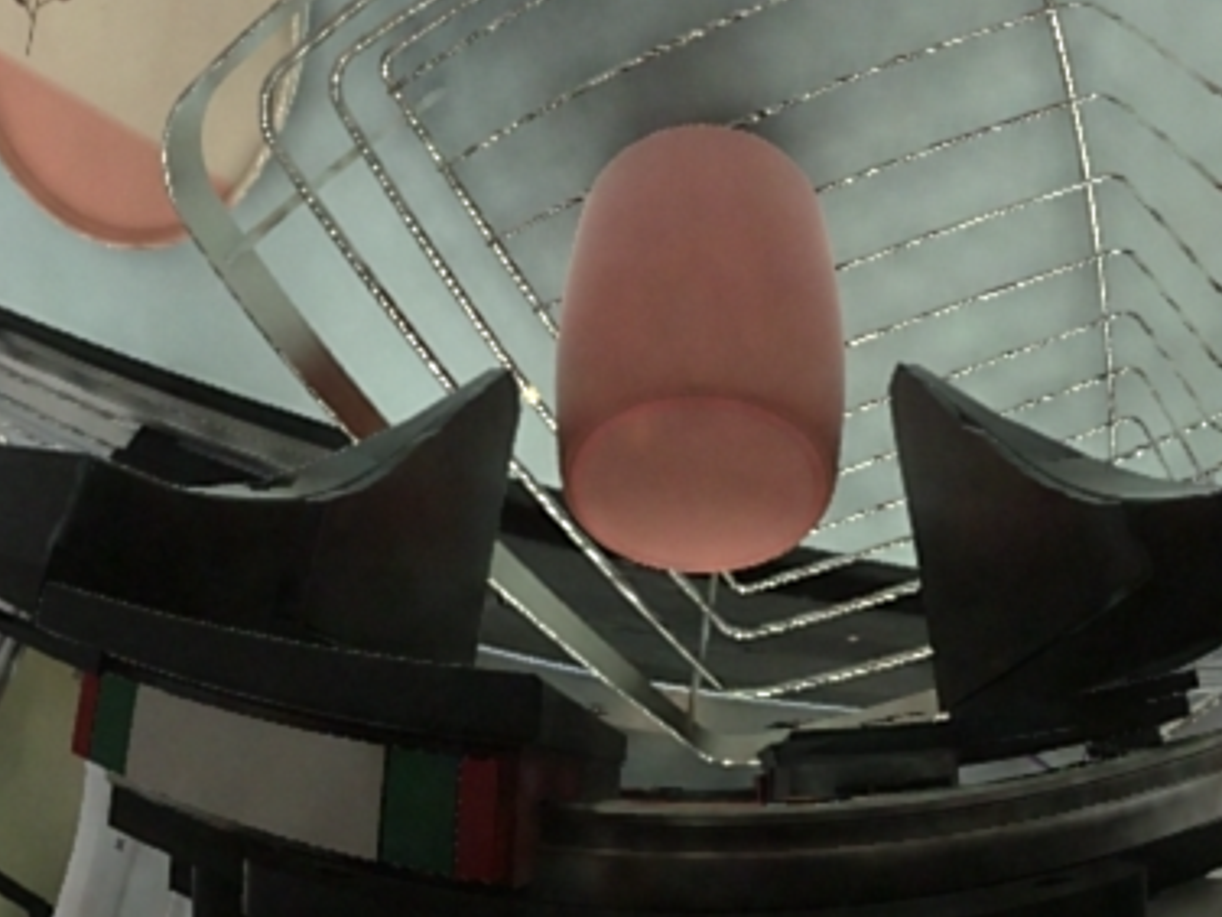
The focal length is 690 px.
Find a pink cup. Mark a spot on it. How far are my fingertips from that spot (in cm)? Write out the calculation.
Where the fingertips would meet: at (703, 360), depth: about 14.6 cm
Pink cup: at (732, 408), depth: about 11.6 cm
Ahead = object depth - fingertip depth = 11.6 - 14.6 = -3.0 cm
Right of the fingertips: about 0.4 cm
Down from the fingertips: about 0.9 cm
Distance = sqrt(ahead^2 + right^2 + down^2) = sqrt((-3.0)^2 + 0.4^2 + 0.9^2) = 3.2 cm
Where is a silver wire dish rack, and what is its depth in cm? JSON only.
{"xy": [287, 339], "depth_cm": 13.8}
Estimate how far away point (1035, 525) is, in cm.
8.2
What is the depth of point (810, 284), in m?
0.145
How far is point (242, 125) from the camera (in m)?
0.206
